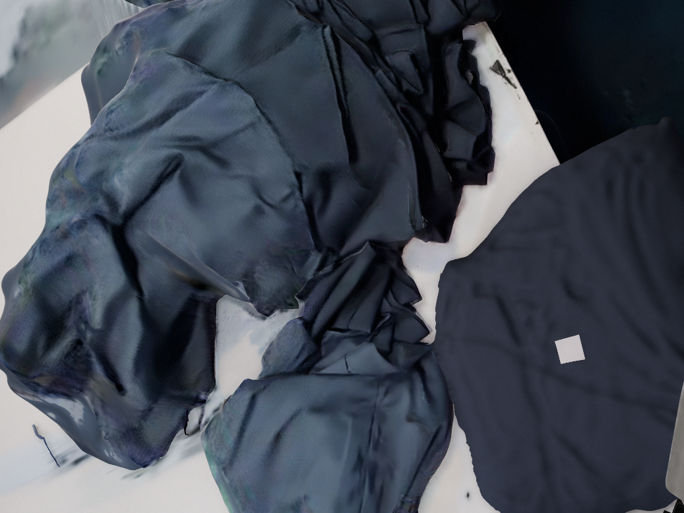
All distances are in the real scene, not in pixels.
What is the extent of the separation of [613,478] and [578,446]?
5.1 centimetres

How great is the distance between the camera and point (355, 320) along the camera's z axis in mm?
1011

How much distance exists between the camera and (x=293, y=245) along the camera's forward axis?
0.981m

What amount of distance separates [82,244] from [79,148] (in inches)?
5.60

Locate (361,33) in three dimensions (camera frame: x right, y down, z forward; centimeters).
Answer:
(2.7, -31.5, 102.8)

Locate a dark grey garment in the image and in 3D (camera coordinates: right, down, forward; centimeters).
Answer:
(591, 241), at (31.1, -1.9, 90.4)

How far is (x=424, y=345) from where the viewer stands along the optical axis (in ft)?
3.243

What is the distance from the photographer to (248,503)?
1.004 metres

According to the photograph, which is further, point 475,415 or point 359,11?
point 359,11

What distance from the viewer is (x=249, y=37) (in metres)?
1.021

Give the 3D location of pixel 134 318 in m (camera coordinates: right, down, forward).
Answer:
(-0.298, 0.088, 1.043)

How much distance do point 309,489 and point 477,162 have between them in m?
0.484

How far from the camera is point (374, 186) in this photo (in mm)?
1003

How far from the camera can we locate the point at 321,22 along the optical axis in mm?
1028

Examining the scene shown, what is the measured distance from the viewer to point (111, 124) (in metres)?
1.026

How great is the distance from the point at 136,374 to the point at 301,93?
0.470m

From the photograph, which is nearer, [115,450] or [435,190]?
[435,190]

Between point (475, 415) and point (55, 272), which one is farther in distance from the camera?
point (55, 272)
